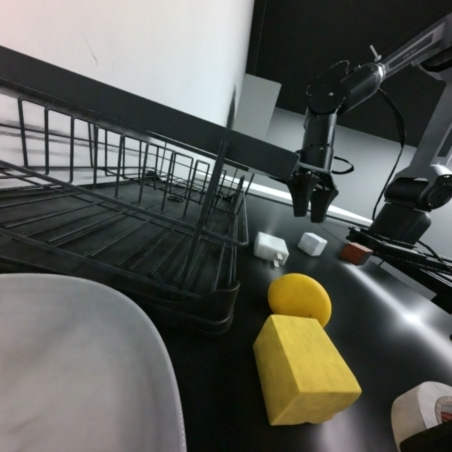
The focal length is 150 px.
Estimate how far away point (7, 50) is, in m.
0.06
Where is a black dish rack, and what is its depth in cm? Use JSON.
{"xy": [120, 113], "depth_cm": 6.9}
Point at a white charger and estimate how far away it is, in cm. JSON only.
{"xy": [268, 243], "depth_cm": 22.0}
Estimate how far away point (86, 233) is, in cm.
15.3
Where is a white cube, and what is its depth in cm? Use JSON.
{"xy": [315, 249], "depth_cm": 27.1}
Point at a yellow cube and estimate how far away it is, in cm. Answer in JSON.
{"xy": [295, 382], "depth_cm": 6.4}
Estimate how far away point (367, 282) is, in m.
0.24
